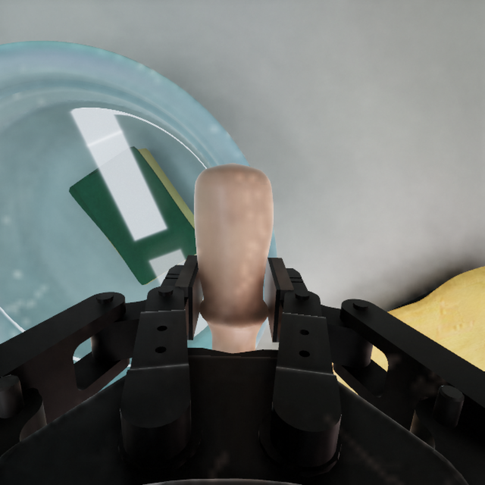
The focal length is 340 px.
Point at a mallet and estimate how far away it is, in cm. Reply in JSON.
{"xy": [232, 313], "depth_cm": 13.5}
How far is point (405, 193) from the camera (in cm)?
29.3
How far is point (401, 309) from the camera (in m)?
0.299
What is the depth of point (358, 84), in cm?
26.8
